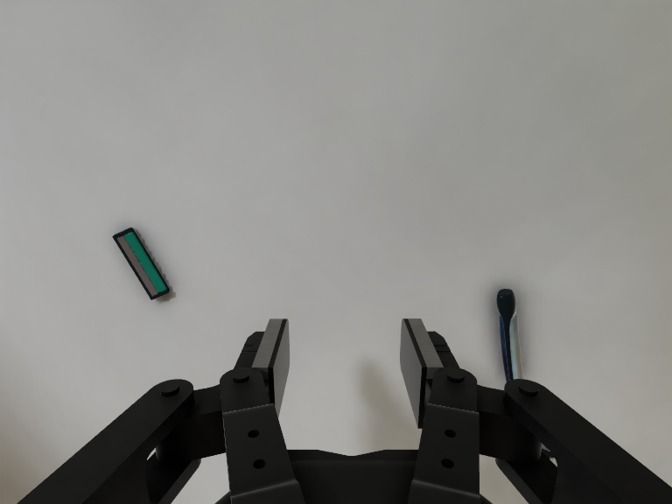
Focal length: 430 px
Depth of the blade cartridge at pixel 144,262 from the viewer?
Answer: ~0.221 meters.
Depth of point 668,4 from the viewer?
Answer: ~0.196 meters.
Depth of the razor handle at pixel 513,338 from the viewer?
Answer: ~0.232 meters.
